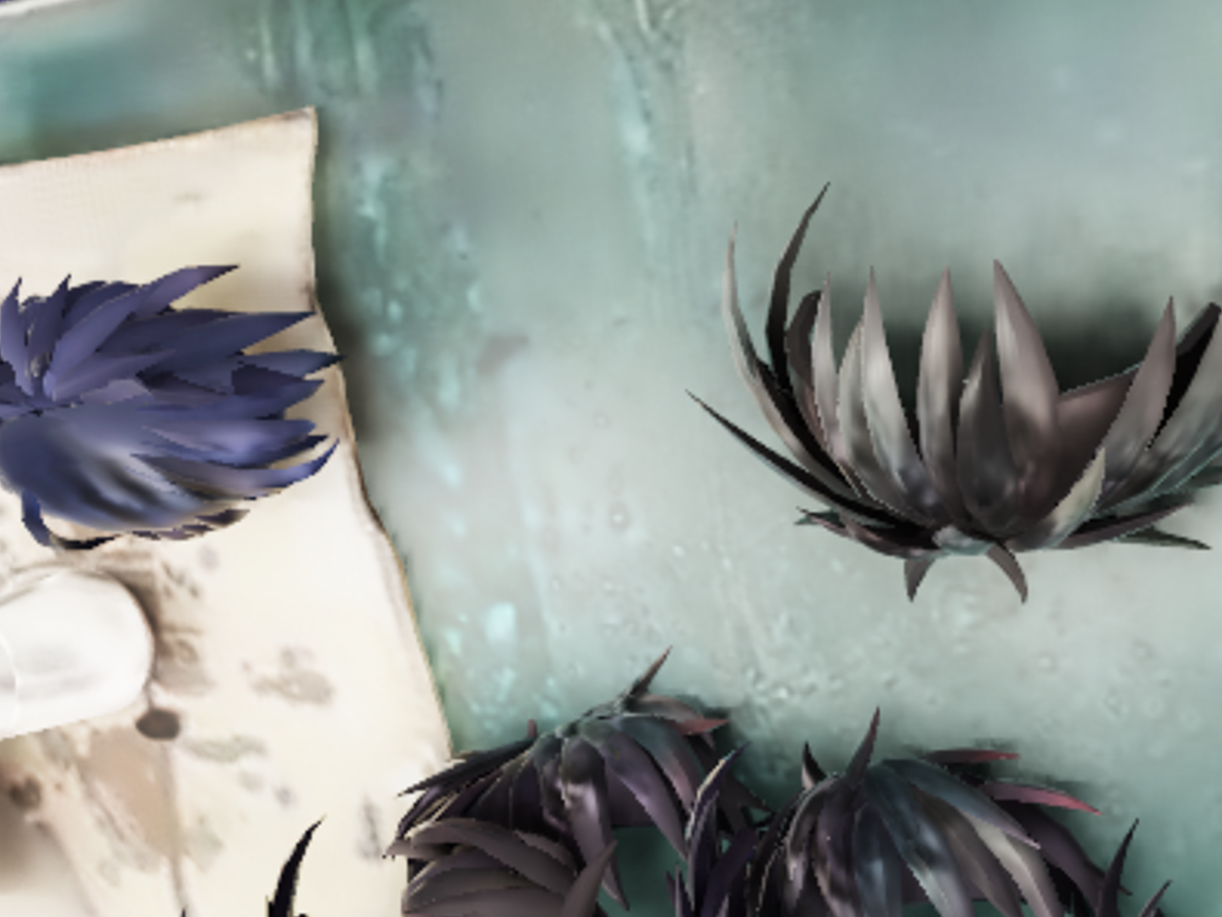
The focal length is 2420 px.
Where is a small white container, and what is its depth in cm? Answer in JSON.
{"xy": [69, 671], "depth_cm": 41.4}
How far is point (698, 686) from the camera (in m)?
0.356
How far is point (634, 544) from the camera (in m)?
0.357
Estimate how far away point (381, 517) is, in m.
0.388
